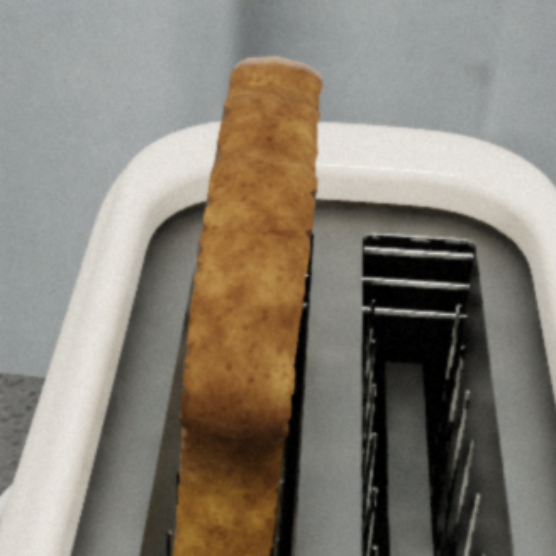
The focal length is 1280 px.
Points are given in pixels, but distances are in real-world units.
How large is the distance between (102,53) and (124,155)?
37 mm

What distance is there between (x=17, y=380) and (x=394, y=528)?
24.3cm

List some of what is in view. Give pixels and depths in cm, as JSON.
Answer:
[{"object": "bread slice", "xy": [270, 155], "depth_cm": 21.8}]

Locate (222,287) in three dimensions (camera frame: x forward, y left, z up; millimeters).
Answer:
(199, 9, -1)

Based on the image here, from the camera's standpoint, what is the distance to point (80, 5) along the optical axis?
1.427 ft

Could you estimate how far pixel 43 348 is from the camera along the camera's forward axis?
0.495 meters

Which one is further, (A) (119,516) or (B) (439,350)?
(B) (439,350)

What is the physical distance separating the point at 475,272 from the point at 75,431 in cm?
12.2

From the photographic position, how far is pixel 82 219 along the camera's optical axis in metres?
0.469

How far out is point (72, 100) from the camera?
450 millimetres

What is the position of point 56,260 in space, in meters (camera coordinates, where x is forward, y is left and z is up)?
(0.478, 0.083, 0.007)

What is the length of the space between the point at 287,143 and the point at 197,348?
0.140ft

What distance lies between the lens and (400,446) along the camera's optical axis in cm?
31.7

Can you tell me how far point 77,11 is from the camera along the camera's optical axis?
0.436m

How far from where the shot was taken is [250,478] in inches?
8.47

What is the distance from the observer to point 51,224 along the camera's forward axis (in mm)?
472
